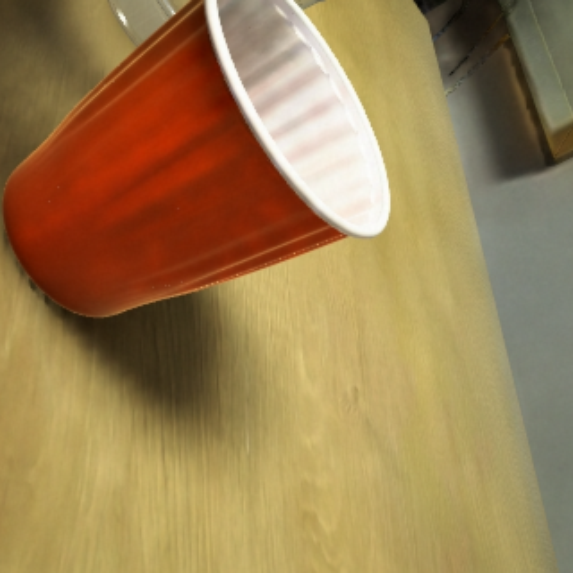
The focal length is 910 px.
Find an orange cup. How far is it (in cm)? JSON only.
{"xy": [215, 183], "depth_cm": 26.6}
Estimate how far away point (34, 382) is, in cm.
29.3
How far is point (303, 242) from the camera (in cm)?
28.7
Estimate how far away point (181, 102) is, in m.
0.261
